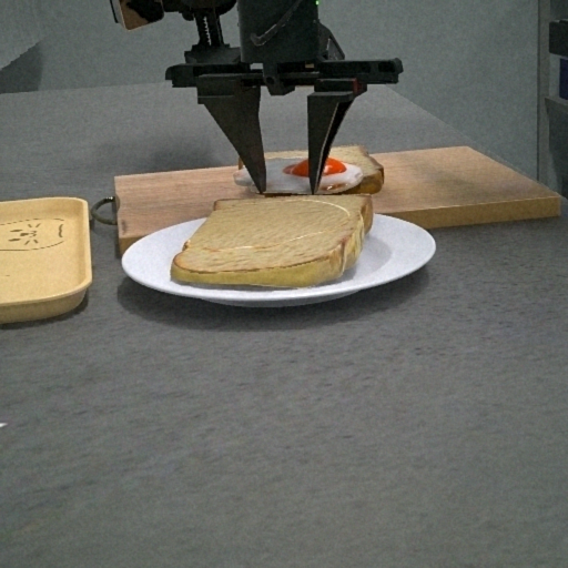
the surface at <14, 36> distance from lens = 257.2cm.
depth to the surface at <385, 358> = 59.2cm.
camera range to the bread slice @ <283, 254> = 68.7cm.
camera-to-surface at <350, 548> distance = 41.1cm.
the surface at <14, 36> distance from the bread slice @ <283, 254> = 205.6cm.
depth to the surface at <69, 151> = 127.1cm.
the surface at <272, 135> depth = 129.1cm.
